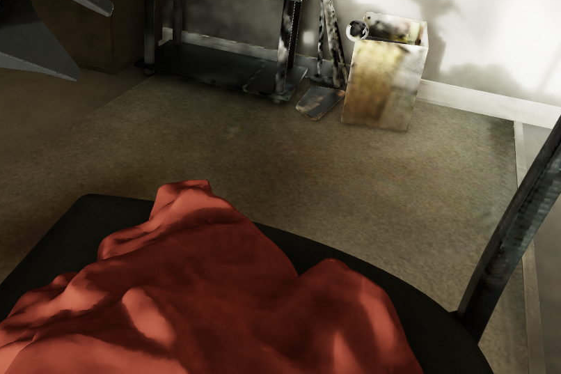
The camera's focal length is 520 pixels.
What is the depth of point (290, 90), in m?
1.901
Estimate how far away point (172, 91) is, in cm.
190.2
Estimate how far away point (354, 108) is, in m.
1.784
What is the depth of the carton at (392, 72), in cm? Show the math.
True span ~ 22.9 cm
Opposite edges: (350, 66), (421, 77)
Span in the image = sqrt((421 - 350)**2 + (77 - 66)**2) = 72 px
Depth = focal length * true span / span in the image = 520 * 22.9 / 72 = 165.4 cm
